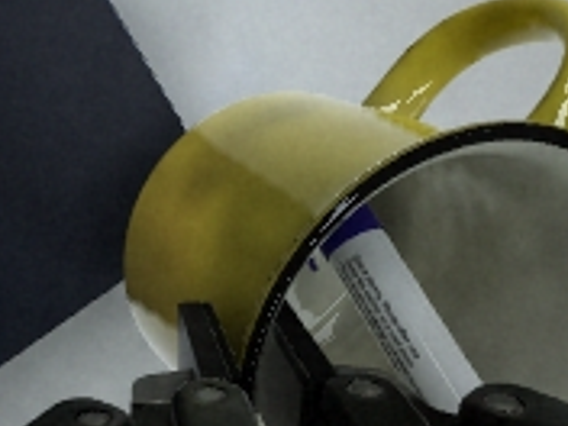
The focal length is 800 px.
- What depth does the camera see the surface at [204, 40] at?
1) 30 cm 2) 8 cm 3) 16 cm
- 1
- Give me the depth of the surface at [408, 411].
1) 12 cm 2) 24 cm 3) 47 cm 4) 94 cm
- 1
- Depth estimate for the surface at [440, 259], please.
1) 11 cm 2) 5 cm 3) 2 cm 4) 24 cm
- 4
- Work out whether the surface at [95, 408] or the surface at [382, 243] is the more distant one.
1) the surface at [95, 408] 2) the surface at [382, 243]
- 2
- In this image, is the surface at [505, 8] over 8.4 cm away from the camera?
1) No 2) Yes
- 2
